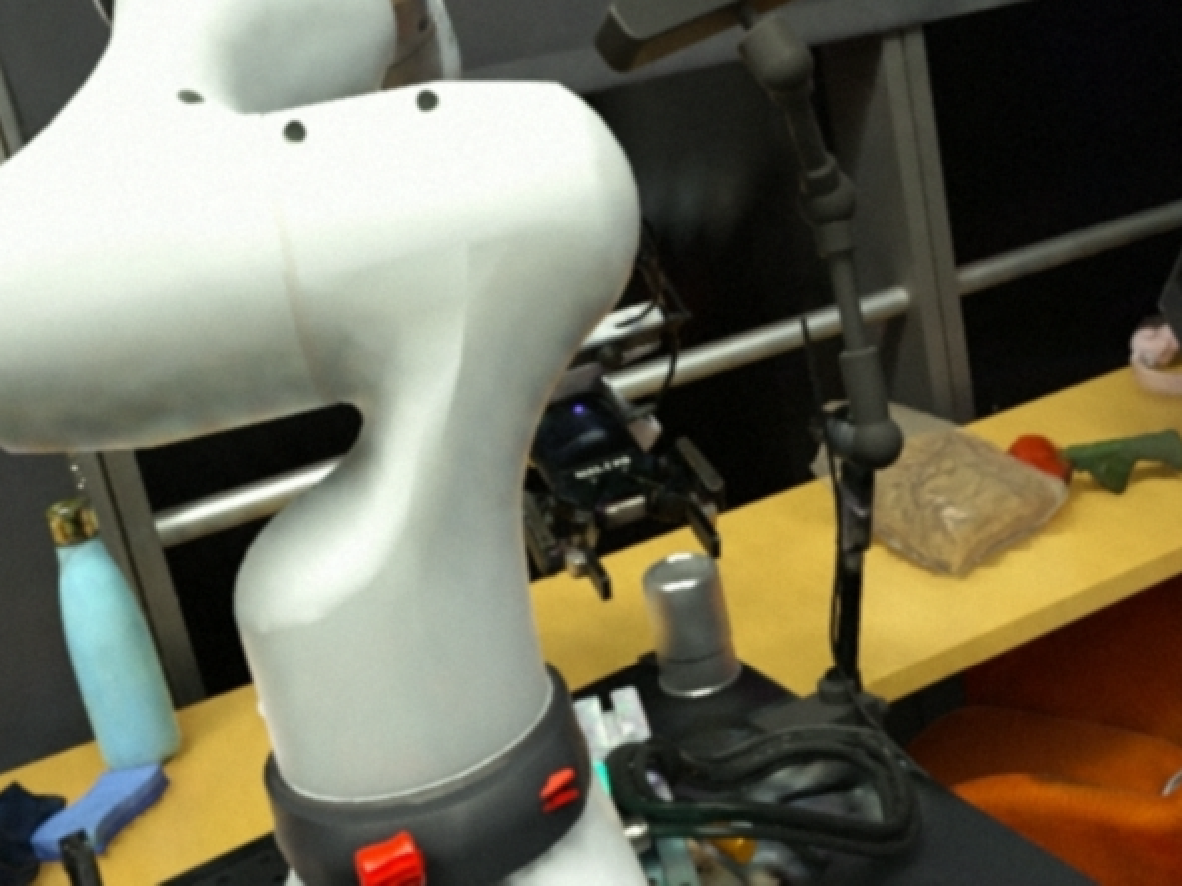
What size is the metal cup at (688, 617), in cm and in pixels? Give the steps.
Physical span ≈ 9.7 cm
Edges: (676, 555), (704, 696)
Span in the image = sqrt((704 - 676)^2 + (696 - 555)^2) = 144 px
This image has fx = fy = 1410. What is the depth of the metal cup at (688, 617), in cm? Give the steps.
Distance = focal length * physical span / span in the image = 1410 * 9.7 / 144 = 95.0 cm
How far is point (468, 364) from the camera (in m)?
0.49
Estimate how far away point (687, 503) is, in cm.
102.5
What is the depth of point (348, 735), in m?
0.51
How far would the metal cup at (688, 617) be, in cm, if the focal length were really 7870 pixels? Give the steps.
Distance = focal length * physical span / span in the image = 7870 * 9.7 / 144 = 530.1 cm
